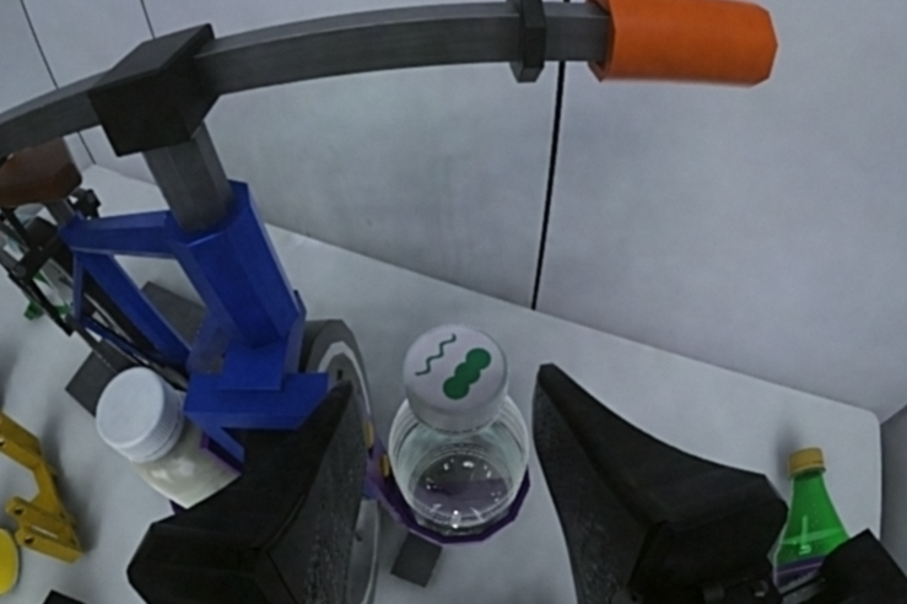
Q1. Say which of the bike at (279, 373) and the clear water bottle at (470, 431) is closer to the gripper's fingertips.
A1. clear water bottle

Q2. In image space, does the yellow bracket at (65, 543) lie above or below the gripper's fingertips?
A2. below

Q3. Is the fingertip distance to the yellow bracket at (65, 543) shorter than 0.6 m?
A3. yes

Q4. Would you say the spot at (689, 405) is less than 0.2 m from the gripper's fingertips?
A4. no

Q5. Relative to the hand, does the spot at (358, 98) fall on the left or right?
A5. left

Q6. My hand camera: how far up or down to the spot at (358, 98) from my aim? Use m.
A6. up: 0.082

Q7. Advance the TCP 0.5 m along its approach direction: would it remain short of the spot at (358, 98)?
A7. no

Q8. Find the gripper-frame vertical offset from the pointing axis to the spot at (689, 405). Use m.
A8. down: 0.149

